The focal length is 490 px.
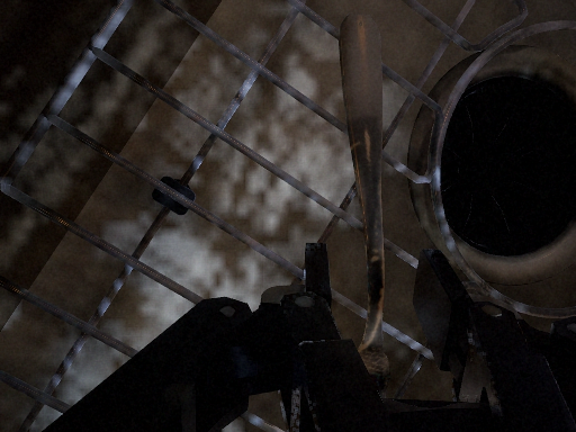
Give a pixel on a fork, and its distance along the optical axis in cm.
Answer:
(357,104), 17.3 cm

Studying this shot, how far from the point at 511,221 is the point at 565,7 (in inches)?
4.28

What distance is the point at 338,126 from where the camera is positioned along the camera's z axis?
7.11 inches

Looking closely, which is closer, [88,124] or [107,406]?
[107,406]

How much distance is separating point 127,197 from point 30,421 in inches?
3.41

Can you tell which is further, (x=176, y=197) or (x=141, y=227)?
(x=141, y=227)

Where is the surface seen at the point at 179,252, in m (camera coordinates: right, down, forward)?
(-0.045, 0.015, 0.204)

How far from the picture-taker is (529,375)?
9.3cm

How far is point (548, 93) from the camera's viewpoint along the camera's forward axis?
0.246 meters

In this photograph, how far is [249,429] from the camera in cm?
21.3

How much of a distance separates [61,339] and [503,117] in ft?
0.786

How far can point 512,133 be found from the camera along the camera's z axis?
268 mm

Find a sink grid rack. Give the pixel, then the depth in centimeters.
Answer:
(178, 199), 17.1 centimeters

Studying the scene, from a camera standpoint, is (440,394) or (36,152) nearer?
(36,152)

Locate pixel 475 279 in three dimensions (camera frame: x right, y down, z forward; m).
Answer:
(0.075, 0.026, 0.198)

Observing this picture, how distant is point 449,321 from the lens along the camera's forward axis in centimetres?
13.1

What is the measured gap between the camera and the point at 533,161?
0.270m

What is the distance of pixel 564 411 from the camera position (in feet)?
0.274

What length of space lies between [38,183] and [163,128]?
52 mm
